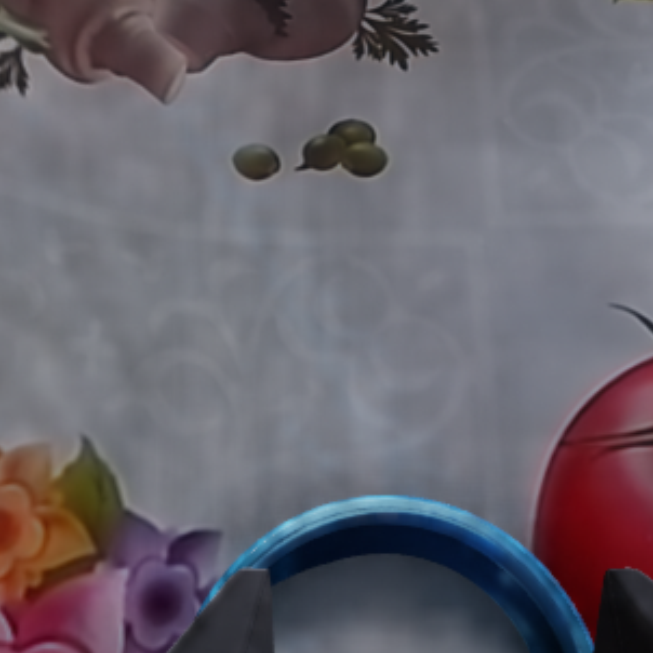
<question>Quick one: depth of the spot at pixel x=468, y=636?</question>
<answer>132mm</answer>
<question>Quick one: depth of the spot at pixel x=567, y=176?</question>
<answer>162mm</answer>
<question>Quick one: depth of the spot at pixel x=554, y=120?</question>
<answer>168mm</answer>
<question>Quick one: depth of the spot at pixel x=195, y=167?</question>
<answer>161mm</answer>
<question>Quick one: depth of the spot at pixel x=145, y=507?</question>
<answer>137mm</answer>
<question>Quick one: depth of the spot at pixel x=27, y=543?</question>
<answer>130mm</answer>
